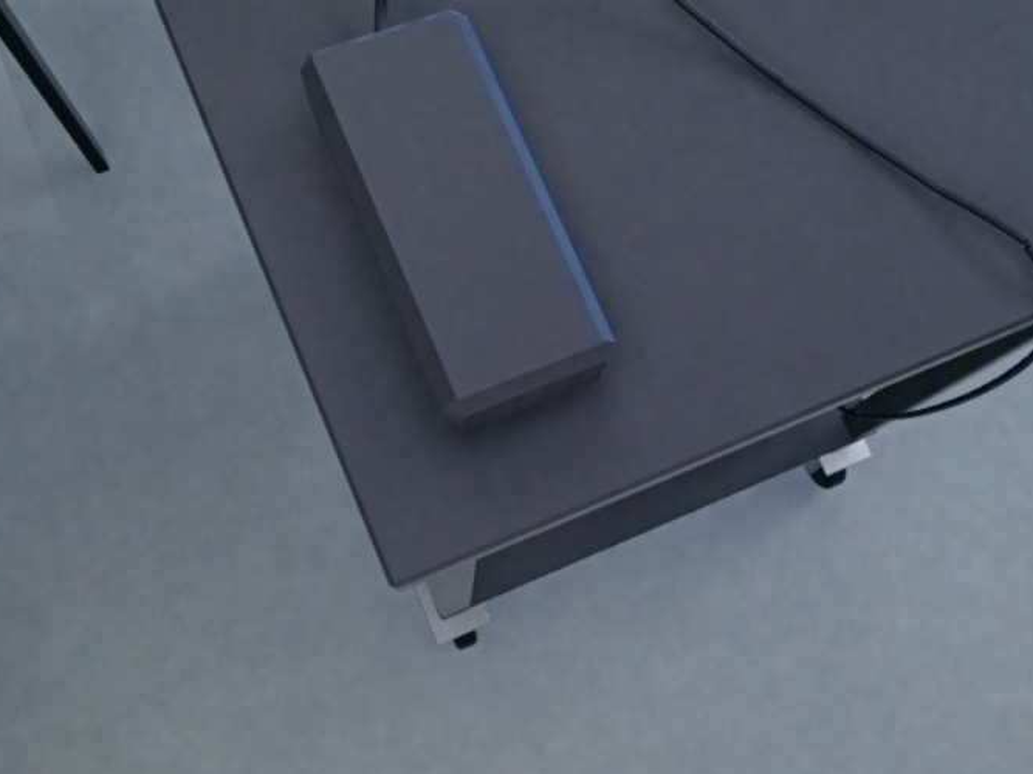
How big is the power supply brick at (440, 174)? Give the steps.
Physical size ≈ 14.1 cm
Edges: (380, 31), (538, 404)
Size in the image = √((538 - 380)² + (404 - 31)²) = 405 px
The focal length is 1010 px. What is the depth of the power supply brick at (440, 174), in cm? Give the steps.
Depth = focal length · physical size / size in the image = 1010 · 14.1 / 405 = 35.2 cm
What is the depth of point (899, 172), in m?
0.400
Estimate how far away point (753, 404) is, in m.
0.373
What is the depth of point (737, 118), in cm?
39.8
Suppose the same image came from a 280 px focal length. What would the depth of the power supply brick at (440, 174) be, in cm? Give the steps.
Depth = focal length · physical size / size in the image = 280 · 14.1 / 405 = 9.7 cm
